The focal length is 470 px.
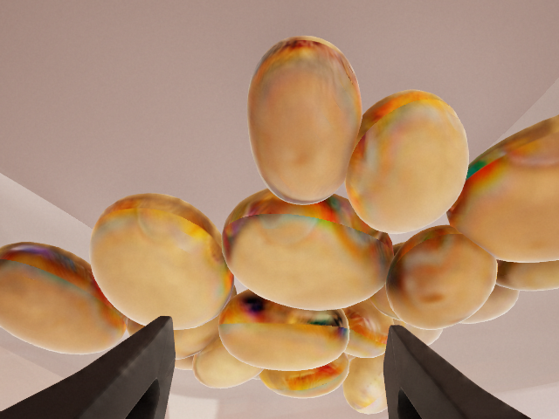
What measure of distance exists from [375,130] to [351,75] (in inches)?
0.72

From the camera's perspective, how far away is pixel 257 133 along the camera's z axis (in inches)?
5.91

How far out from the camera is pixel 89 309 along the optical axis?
0.247 meters

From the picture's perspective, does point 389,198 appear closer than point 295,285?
Yes

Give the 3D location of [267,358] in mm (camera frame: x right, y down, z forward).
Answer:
(-5, 67, 214)

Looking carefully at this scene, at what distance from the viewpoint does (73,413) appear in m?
0.066

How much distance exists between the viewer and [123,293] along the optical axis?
19.6 cm

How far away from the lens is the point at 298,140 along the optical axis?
0.469 ft

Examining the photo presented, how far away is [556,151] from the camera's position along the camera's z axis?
15.3 cm

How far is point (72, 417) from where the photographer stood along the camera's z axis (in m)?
0.064

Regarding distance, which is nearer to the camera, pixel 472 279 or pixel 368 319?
pixel 472 279

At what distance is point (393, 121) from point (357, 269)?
0.069m

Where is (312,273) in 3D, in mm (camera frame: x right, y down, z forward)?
(13, 25, 183)

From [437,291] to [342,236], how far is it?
42mm

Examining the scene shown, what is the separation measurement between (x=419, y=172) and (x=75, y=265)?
18.3 cm

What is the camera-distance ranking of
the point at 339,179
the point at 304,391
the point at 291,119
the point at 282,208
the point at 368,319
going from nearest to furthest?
the point at 291,119 < the point at 339,179 < the point at 282,208 < the point at 368,319 < the point at 304,391

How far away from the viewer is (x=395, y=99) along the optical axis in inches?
5.74
